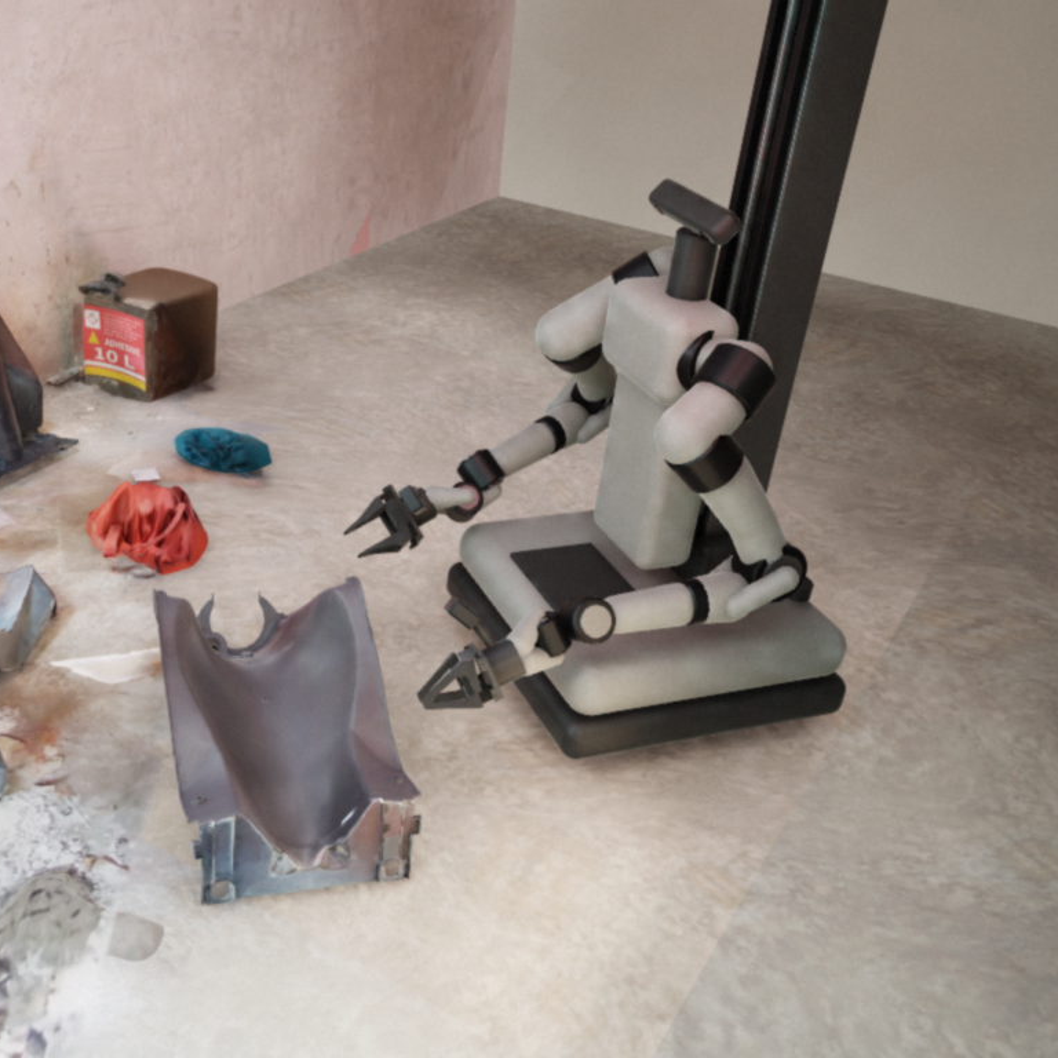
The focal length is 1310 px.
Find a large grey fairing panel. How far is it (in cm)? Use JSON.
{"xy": [320, 784], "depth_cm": 180.0}
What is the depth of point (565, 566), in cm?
208.6
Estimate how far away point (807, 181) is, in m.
1.772
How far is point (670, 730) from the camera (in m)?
1.936
